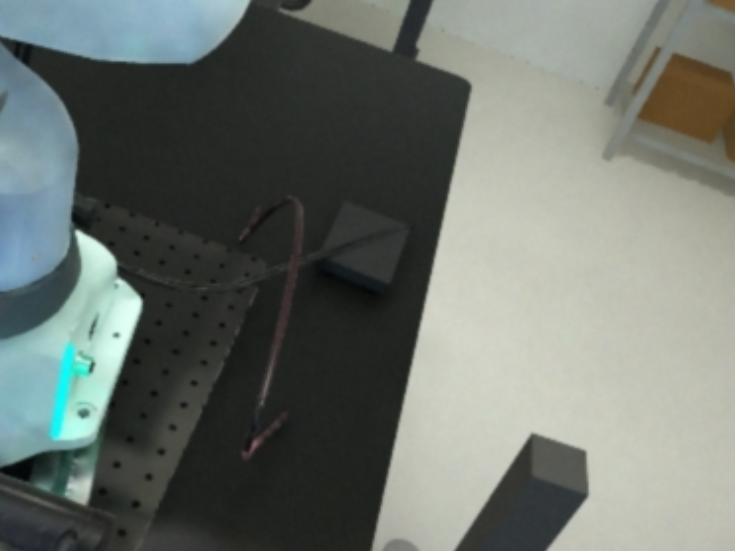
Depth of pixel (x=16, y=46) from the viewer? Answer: Looks like 510 mm.
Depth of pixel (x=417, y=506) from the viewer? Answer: Looks like 1644 mm.
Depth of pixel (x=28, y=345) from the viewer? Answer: Looks like 529 mm.
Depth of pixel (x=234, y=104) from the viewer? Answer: Looks like 1105 mm.
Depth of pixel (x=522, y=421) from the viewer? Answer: Looks like 1896 mm.
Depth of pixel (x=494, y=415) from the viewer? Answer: Looks like 1883 mm.
